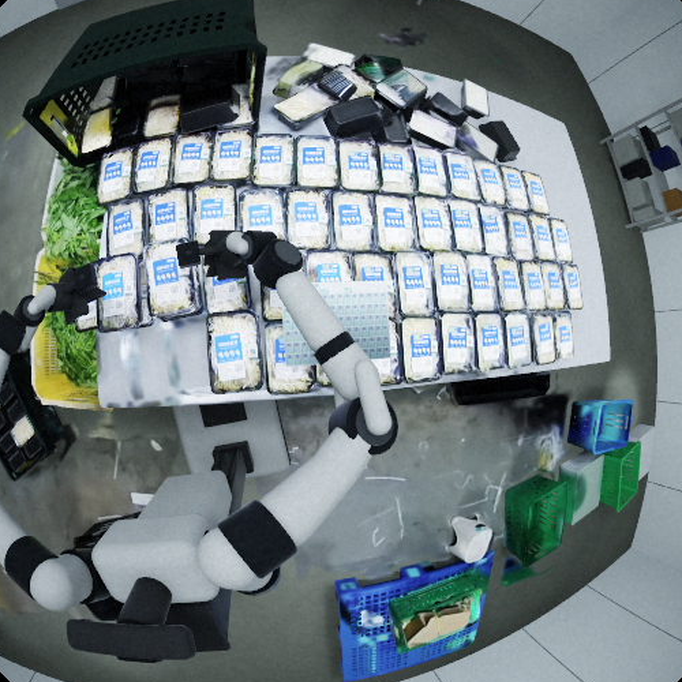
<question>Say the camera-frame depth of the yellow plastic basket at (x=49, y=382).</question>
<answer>94.5 cm</answer>
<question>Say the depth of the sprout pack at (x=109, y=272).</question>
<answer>63.6 cm</answer>
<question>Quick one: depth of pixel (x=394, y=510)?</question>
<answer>173.1 cm</answer>
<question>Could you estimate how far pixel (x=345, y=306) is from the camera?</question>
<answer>82.8 cm</answer>
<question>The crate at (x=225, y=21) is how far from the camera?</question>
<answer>50.1 cm</answer>
